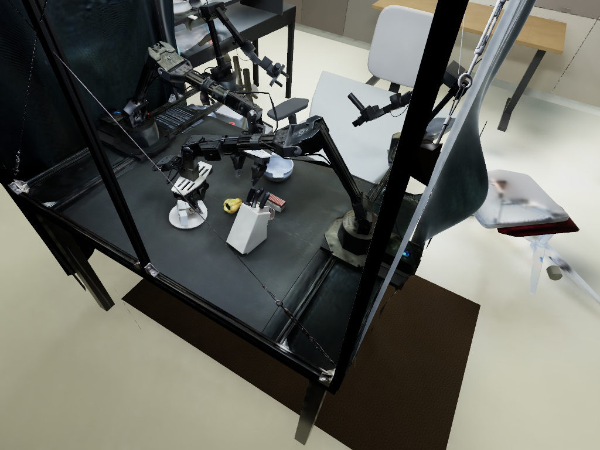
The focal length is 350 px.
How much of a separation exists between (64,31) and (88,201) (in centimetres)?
59.4

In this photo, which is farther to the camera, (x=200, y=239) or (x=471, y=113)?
(x=200, y=239)

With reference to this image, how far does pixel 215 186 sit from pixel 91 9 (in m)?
0.72

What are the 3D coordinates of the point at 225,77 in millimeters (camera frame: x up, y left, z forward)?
(691, 350, 1646)

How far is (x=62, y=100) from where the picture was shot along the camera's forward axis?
122.3cm

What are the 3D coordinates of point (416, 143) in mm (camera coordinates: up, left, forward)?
(81, -115, 347)

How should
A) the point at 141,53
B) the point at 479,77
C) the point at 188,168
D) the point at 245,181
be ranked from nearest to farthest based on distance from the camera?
the point at 479,77, the point at 188,168, the point at 245,181, the point at 141,53

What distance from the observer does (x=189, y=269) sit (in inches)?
40.55

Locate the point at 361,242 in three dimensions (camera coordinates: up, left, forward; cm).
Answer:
(-5.2, -17.9, 102.9)

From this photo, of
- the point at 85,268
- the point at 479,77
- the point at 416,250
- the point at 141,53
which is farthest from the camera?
the point at 85,268

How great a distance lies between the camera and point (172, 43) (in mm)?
1612

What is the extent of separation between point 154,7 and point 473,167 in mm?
1289

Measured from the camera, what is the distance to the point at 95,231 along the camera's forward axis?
110.0 cm

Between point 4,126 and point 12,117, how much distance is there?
0.04 m

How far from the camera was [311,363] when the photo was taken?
33.46 inches

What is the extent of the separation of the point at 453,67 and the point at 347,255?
70.5cm

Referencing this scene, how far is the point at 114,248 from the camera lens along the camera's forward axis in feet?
3.43

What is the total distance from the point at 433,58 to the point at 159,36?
145.6 cm

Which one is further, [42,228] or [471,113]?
[42,228]

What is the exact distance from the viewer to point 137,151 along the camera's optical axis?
4.350ft

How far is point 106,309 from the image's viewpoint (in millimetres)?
1722

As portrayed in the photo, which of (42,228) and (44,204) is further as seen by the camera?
(42,228)

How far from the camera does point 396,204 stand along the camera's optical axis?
1.332ft
